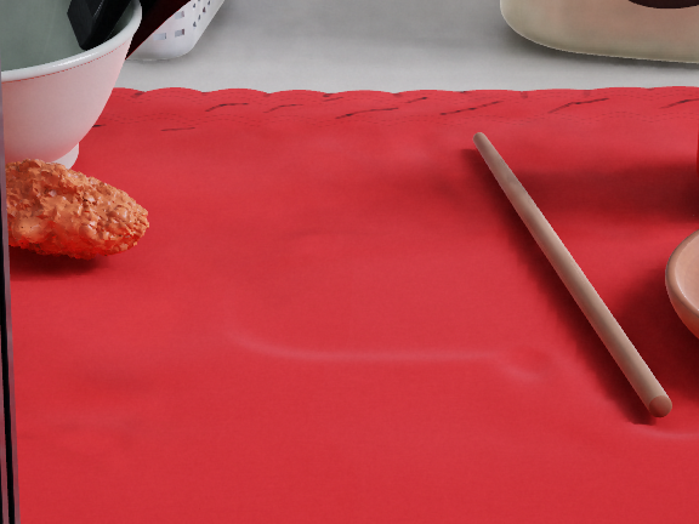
Q: Estimate the true distance between the brown chopstick at pixel column 580, row 290 and the point at column 182, row 471. Report lengths in centimeters.
A: 16.7
Q: between the point at column 425, row 422 and the point at column 381, row 92 which is further from camera
A: point at column 381, row 92
Q: Find the distance between the point at column 79, row 60 and the camera. Report lengths in centimeters.
A: 116.9
